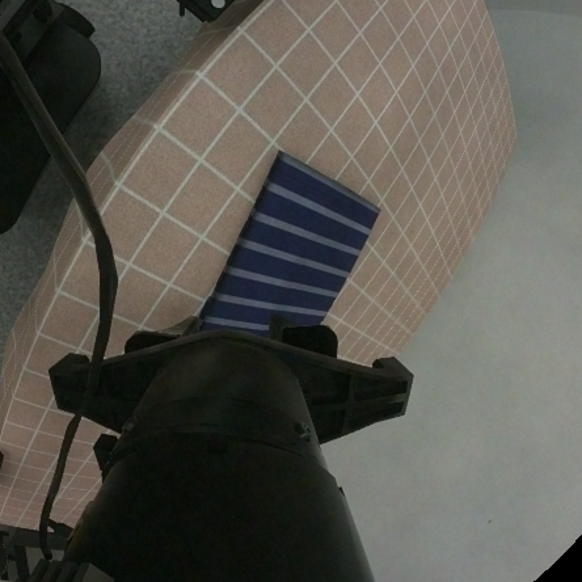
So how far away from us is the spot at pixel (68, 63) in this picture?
40.1 cm
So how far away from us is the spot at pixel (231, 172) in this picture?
21.4 cm
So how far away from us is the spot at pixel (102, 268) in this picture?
5.8 cm
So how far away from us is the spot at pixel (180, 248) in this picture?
22.4 cm
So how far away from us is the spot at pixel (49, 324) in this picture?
19.0 cm
